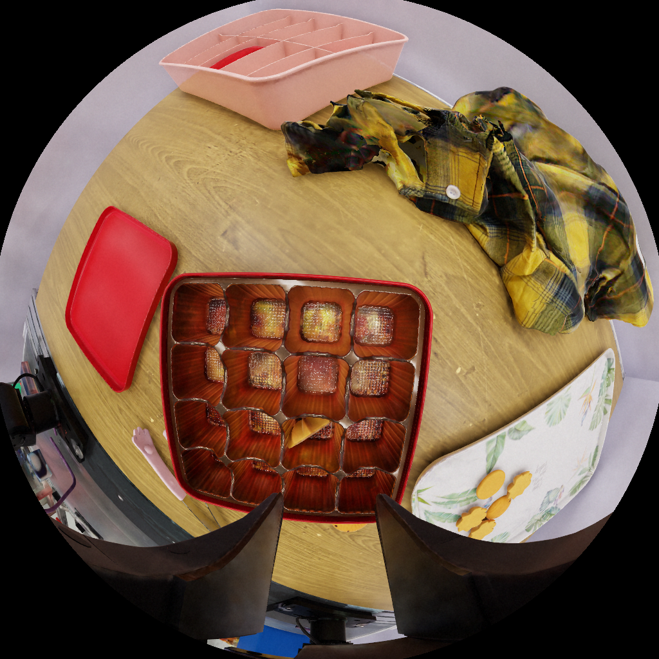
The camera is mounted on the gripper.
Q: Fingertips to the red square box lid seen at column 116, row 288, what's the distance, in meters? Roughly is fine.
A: 0.30 m
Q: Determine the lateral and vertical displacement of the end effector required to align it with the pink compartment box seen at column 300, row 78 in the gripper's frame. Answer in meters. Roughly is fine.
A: 0.03 m to the left / 0.28 m up
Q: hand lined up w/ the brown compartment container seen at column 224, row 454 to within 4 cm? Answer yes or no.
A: no
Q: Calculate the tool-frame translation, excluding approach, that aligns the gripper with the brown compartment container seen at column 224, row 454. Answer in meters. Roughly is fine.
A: 0.08 m to the left / 0.03 m down
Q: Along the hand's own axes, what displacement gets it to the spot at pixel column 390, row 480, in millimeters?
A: 48 mm to the right / 55 mm down / 40 mm forward
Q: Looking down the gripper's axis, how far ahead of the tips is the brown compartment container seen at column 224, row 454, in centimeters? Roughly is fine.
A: 4 cm
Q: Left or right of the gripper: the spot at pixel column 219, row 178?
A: left
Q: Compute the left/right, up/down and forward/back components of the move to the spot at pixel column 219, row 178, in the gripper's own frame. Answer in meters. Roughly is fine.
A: 0.12 m to the left / 0.19 m up / 0.17 m forward
